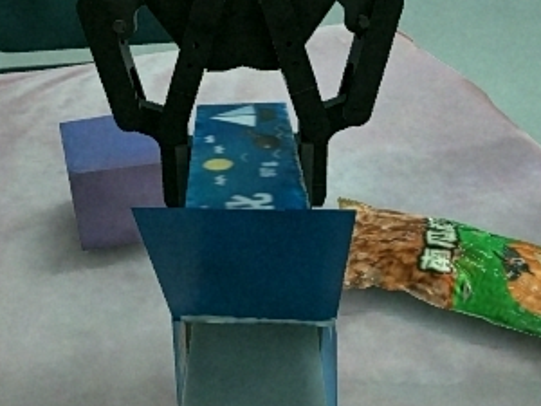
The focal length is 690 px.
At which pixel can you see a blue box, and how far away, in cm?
[258, 228], 14.4 cm

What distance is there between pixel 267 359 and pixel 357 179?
0.416 metres

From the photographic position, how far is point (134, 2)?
0.283 meters

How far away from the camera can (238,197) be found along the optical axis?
257 millimetres

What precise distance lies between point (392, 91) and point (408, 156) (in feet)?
0.385

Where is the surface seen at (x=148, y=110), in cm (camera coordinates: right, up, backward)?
(-5.3, 4.0, -29.6)

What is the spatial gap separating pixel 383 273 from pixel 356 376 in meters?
0.074

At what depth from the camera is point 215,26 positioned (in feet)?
0.899

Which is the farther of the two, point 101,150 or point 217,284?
point 101,150

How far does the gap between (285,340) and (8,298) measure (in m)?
0.337

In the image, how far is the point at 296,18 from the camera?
0.283 meters

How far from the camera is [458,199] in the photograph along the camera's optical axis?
56.7cm

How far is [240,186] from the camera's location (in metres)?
0.266

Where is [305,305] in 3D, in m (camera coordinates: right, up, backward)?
(0.009, -0.026, -0.175)

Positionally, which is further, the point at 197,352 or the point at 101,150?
the point at 101,150

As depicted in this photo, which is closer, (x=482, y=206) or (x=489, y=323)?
(x=489, y=323)

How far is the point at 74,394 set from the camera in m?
0.411

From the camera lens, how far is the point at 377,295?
1.577 feet
